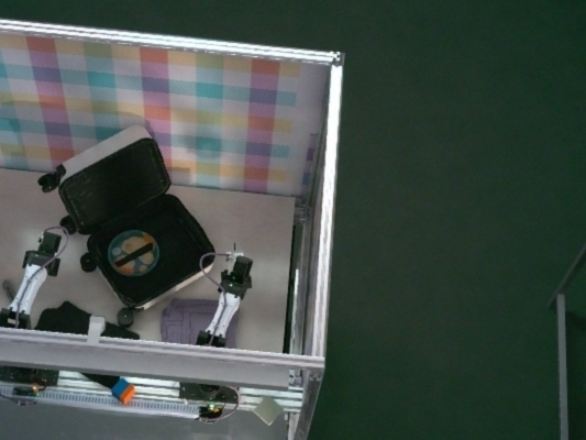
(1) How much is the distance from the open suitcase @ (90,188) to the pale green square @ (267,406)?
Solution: Estimated: 0.95 meters.
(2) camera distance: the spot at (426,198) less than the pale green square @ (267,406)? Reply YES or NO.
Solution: NO
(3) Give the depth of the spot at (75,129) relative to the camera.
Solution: 4.41 meters or so.
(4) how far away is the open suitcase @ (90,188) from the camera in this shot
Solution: 4.33 meters, roughly.
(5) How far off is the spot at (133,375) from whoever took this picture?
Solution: Maybe 3.36 meters.
